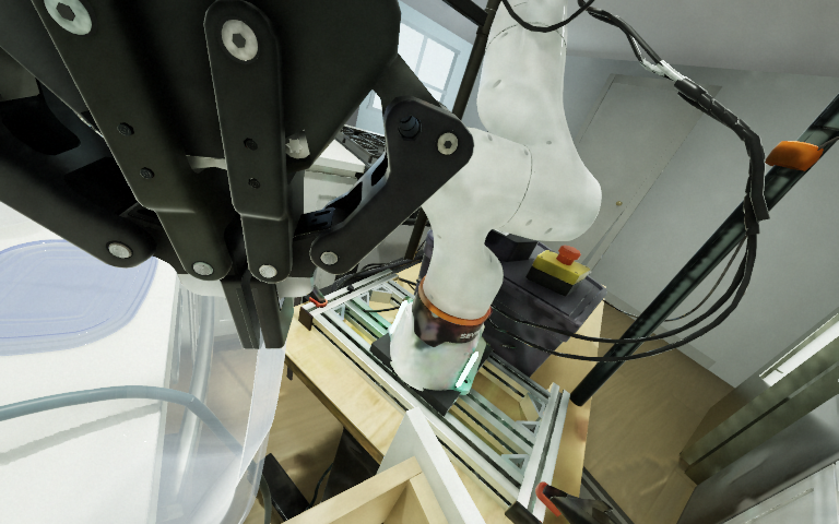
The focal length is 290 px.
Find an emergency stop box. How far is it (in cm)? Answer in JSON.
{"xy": [552, 270], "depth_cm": 58.4}
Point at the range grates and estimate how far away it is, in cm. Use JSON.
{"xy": [346, 132], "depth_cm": 137.8}
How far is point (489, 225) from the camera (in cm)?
35.1
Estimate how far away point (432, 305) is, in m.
0.423
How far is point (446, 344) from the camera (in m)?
0.441
